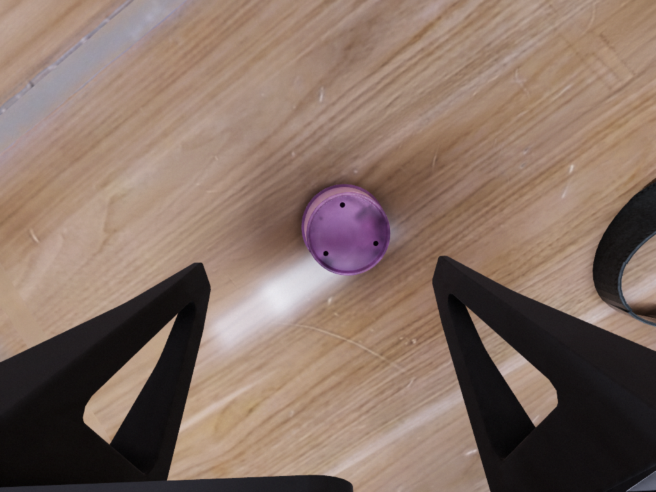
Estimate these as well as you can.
what is distance of the purple round container near <362, 229> to the camera
Answer in m. Return JSON. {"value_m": 0.176}
Could you estimate how far the black belt near <623, 227> is from the camera? Answer in m. Return JSON. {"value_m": 0.209}
Distance of pixel <646, 280> from camera < 0.4 m? Return JSON. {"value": true}
